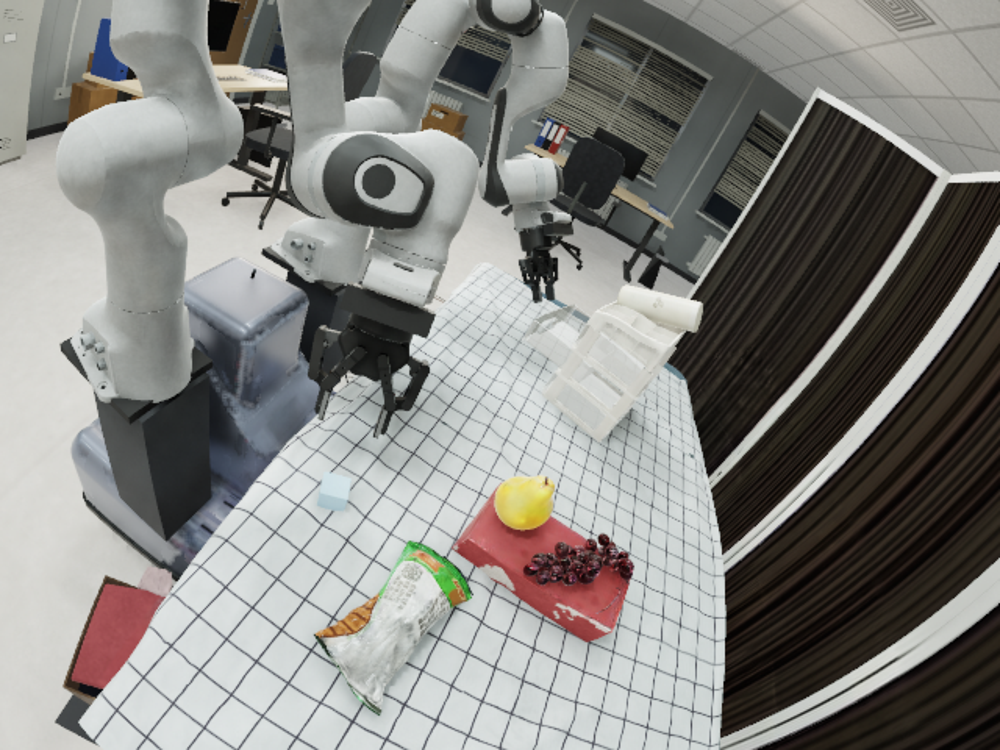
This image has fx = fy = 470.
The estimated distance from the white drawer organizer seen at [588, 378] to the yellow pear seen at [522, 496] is 56.6 cm.
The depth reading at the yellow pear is 56.4 cm.
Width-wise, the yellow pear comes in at 7.2 cm.
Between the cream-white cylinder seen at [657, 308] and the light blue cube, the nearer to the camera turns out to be the light blue cube.
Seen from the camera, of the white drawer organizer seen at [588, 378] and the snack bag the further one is the white drawer organizer.
